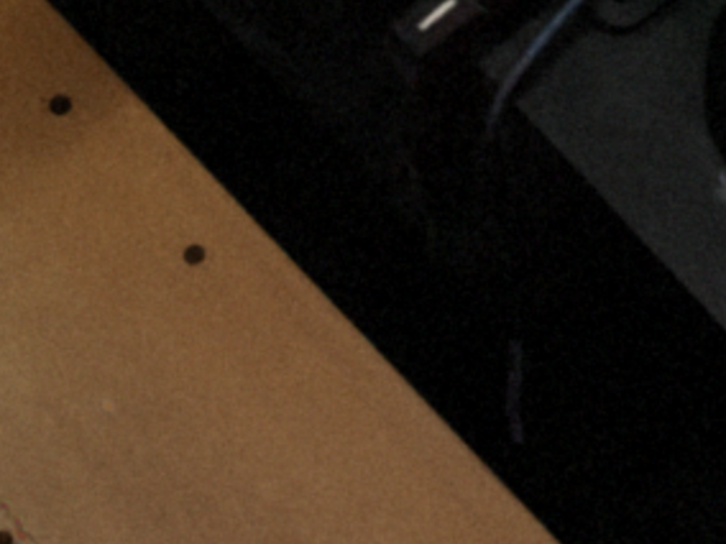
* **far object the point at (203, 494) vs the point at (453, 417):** The point at (453, 417).
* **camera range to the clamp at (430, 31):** 5 feet.
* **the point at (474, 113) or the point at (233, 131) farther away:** The point at (233, 131).
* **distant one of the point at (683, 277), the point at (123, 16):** The point at (123, 16).
